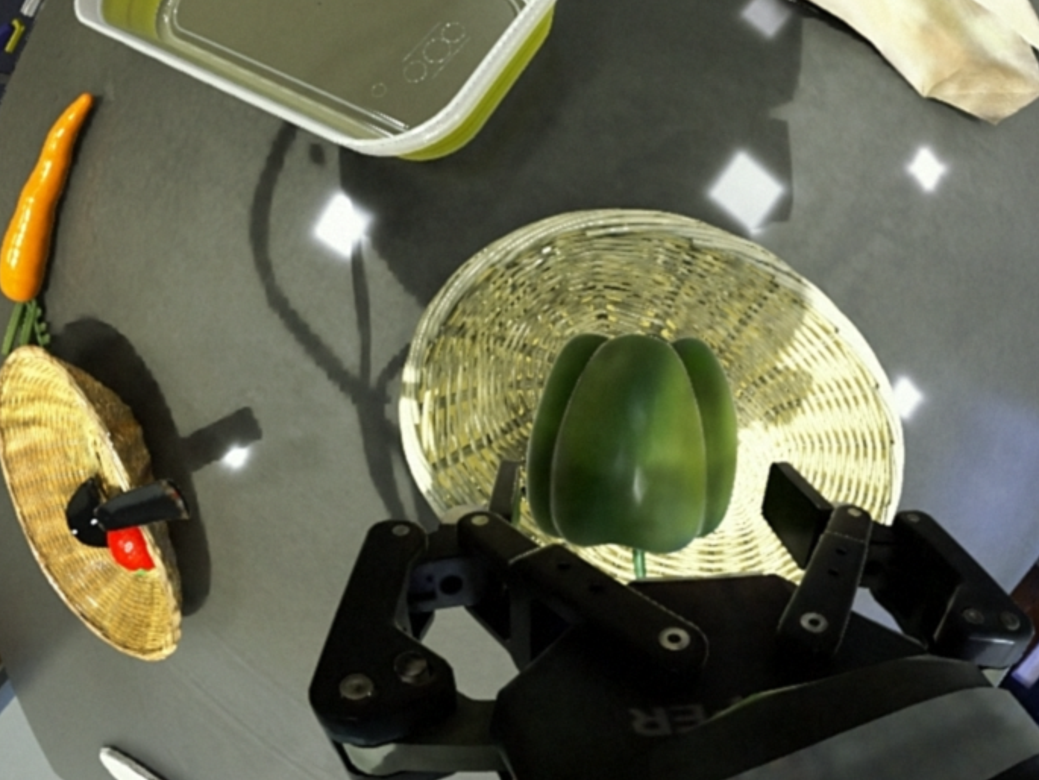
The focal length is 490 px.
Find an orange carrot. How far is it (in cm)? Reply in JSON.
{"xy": [18, 279], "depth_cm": 16.4}
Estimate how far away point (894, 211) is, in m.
0.197
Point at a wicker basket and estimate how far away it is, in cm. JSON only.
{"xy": [38, 421], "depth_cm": 19.2}
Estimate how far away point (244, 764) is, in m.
0.333
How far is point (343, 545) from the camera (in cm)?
24.4
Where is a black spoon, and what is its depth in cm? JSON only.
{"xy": [96, 512], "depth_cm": 17.9}
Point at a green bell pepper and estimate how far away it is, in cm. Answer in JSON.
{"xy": [657, 405], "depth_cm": 14.9}
